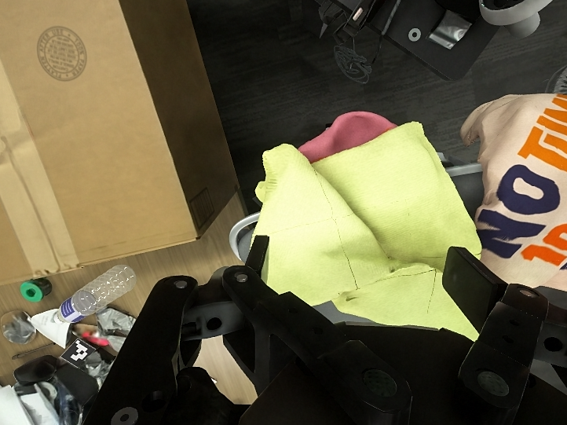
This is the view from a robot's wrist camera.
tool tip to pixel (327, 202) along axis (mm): 60
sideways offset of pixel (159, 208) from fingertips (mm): left 189
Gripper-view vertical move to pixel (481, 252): down
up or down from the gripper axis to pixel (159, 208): down
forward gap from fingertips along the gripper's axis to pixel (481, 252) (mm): 104
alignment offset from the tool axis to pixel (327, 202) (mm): left 8, up 6
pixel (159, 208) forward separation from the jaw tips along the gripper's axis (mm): 205
